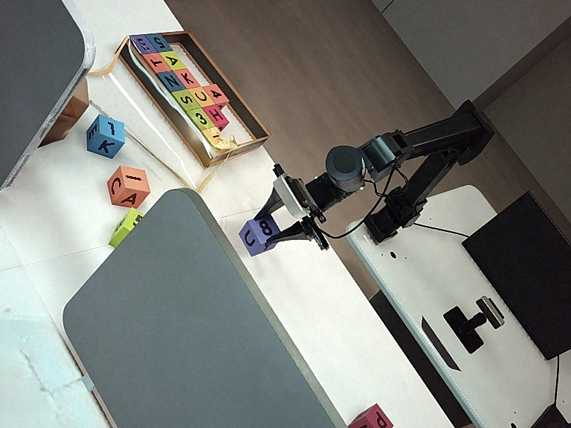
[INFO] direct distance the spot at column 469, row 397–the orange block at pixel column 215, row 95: 86 cm
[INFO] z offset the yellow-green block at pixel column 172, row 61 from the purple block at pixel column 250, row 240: 26 cm
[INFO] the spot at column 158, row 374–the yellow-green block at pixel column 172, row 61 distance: 81 cm
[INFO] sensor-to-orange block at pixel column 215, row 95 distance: 156 cm
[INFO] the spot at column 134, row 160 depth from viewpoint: 135 cm
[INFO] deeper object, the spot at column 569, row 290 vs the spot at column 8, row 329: the spot at column 569, row 290
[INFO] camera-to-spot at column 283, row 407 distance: 80 cm
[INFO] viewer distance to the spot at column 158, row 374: 91 cm
